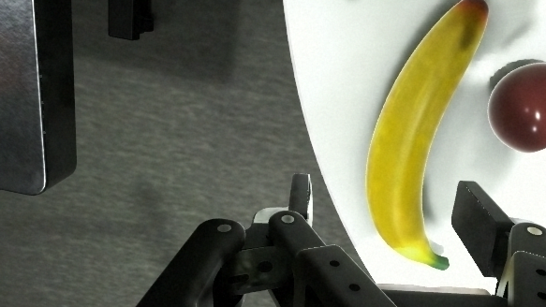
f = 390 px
> Euclidean distance, fingertips → the yellow banana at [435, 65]? [cm]
9.8
> Along the approach direction, how far must the gripper still advance to reach the spot at [395, 260]? [cm]
10.6
> Which way, and how far, should the hand shift sideways to be centered on the spot at [494, 29]? [cm] Positive means left.
-8.5
> Please report the left/right offset of the spot at [395, 260] from the gripper. [cm] Count left as positive.
-3.8
